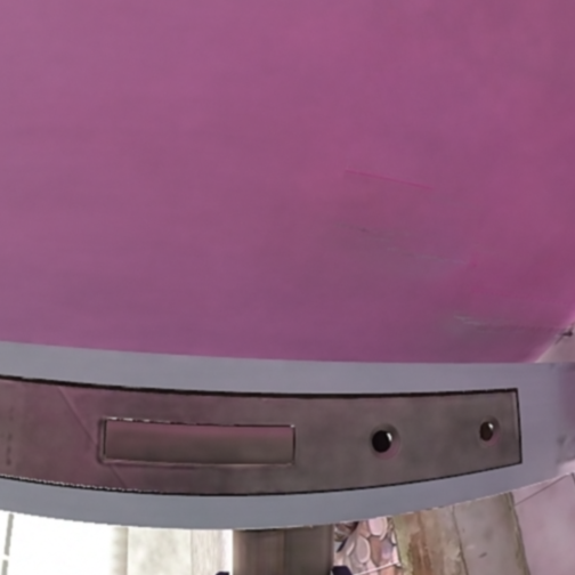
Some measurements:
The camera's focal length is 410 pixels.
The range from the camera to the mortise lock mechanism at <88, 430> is 7 cm.
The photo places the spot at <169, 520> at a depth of 7 cm.
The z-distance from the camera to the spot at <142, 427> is 8 cm.
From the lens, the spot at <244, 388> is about 9 cm away.
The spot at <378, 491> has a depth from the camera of 8 cm.
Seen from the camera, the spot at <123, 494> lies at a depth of 7 cm.
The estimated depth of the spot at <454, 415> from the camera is 10 cm.
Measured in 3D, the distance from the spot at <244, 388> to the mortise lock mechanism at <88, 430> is 3 cm.
